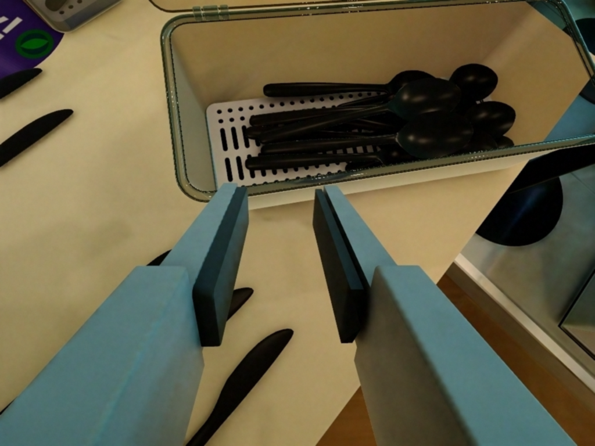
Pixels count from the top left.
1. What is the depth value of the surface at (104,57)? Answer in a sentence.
It's roughly 8.1 in from the lens.
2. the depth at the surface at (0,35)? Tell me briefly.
Maybe 8.0 in.
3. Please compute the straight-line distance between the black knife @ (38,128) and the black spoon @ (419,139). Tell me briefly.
~10.8 in
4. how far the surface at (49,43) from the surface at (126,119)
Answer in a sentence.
They're about 3.6 in apart.
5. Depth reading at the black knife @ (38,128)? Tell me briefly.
Around 7.4 in.
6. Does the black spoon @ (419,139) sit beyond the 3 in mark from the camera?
yes
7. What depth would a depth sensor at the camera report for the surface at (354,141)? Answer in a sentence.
The camera is 7.0 in from the surface at (354,141).
